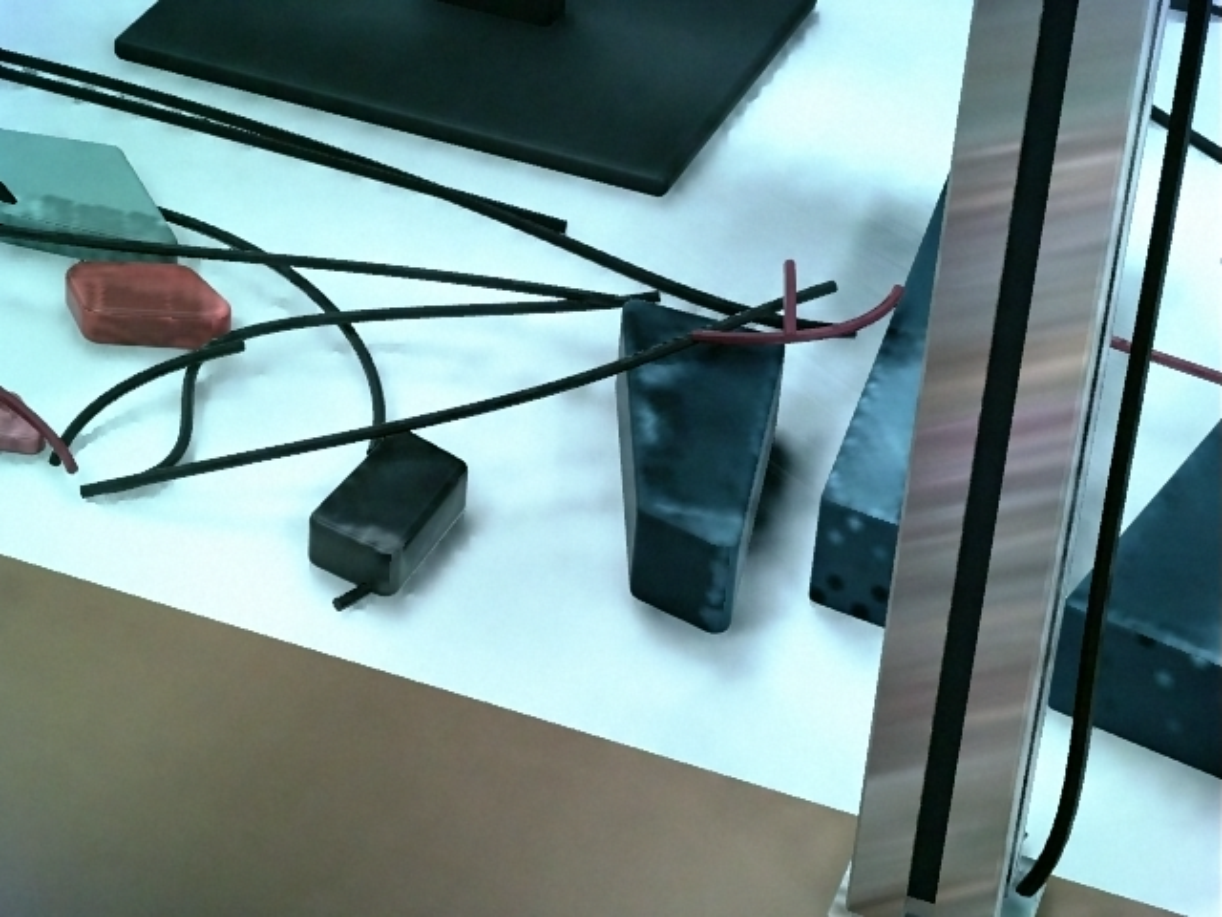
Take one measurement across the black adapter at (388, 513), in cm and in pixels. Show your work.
Physical span ≈ 3.4 cm
Endpoints: (345, 478), (433, 549)
Span in pixels = √((433 - 345)² + (549 - 478)²) = 113 px
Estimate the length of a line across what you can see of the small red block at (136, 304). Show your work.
Physical span ≈ 5.7 cm
Endpoints: (65, 301), (230, 309)
Span in pixels = √((230 - 65)² + (309 - 301)²) = 165 px
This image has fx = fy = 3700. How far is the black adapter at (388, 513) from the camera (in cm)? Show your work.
Distance from the camera = focal length × physical span / span in pixels = 3700 × 3.4 / 113 = 111.3 cm
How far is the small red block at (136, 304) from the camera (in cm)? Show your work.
Distance from the camera = focal length × physical span / span in pixels = 3700 × 5.7 / 165 = 127.8 cm
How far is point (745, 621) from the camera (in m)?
1.109
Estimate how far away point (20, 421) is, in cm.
115.5
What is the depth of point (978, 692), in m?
0.935
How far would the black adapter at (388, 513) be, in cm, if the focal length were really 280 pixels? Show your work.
Distance from the camera = focal length × physical span / span in pixels = 280 × 3.4 / 113 = 8.4 cm
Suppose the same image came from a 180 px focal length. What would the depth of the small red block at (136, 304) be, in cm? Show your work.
Distance from the camera = focal length × physical span / span in pixels = 180 × 5.7 / 165 = 6.2 cm
